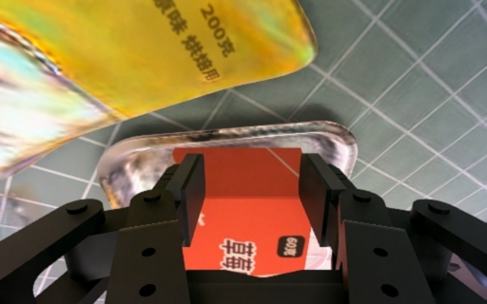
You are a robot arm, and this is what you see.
fingertip approach distance the surface at x=396, y=73 (m): 0.07
forward reach from the gripper tips to the surface at x=16, y=228 (m): 0.08
approach-axis distance from the jaw tips to the surface at x=448, y=96 (m): 0.09
the surface at x=16, y=228 lateral position vs fingertips (m; positive means left): 0.19
the surface at x=448, y=96 horizontal offset from tool tip (m; positive means left): -0.14
the surface at x=396, y=73 lateral side relative to the gripper: right
